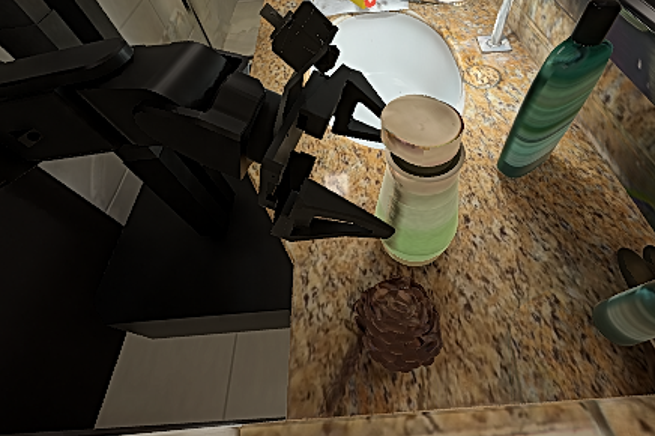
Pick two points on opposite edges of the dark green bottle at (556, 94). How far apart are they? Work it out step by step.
Real span ≈ 14.7 cm
Edge pixels: (507, 177), (585, 46)
Apparent span = √((585 − 507)² + (177 − 46)²) = 152 px
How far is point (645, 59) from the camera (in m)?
0.286
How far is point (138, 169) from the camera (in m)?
0.681
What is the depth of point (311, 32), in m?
0.161
